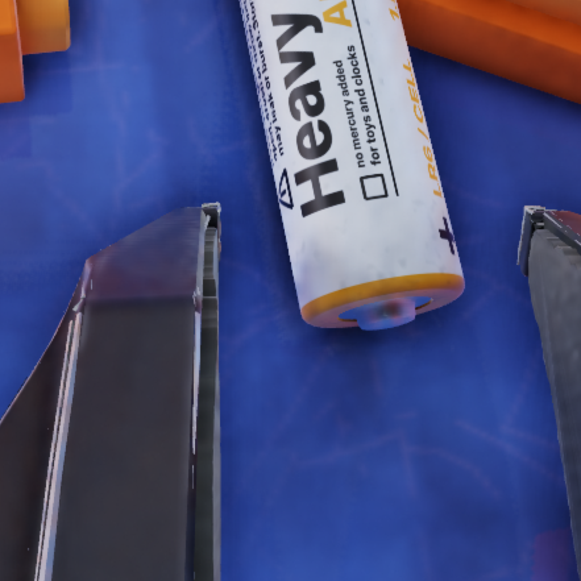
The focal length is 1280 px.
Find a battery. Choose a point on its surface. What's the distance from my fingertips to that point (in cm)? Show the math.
Where the fingertips would meet: at (350, 232), depth ≈ 10.6 cm
Battery: at (382, 153), depth ≈ 10.7 cm
Ahead = object depth - fingertip depth = 10.7 - 10.6 = 0.1 cm
Right of the fingertips ≈ 0.3 cm
Down from the fingertips ≈ -0.6 cm
Total distance = √(ahead² + right² + down²) = √(0.1² + 0.3² + (-0.6)²) = 0.7 cm
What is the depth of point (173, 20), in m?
0.126
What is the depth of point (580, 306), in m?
0.088
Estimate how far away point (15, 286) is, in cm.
11.5
